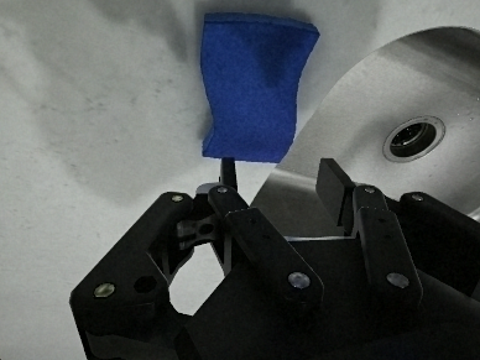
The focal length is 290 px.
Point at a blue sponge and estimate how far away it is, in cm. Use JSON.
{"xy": [261, 129], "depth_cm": 23.4}
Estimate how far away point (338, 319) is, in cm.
7.0
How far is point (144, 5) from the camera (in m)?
0.192
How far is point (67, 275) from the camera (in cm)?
42.5
